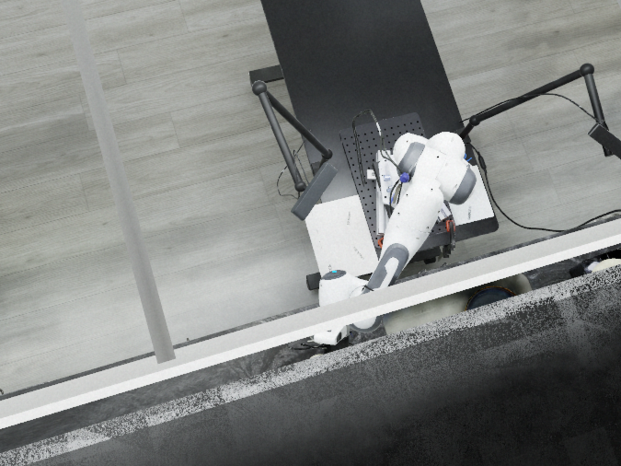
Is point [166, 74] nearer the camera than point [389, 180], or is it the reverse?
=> point [389, 180]
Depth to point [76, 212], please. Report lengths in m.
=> about 3.48 m
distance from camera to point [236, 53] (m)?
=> about 3.76 m
